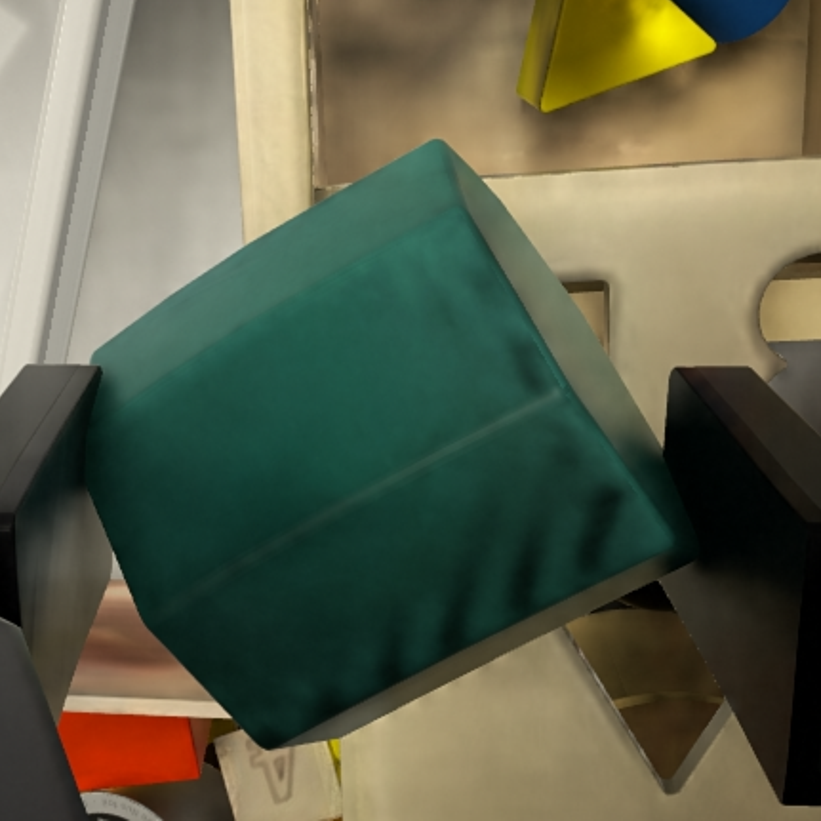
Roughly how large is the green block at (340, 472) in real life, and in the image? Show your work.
Real size ≈ 4.7 cm
Endpoints: (129, 590), (594, 332)
Size in pixels = √((594 - 129)² + (590 - 332)²) = 532 px
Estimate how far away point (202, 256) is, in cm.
33.8
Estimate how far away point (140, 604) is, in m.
0.106
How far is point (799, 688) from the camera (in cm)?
8.7
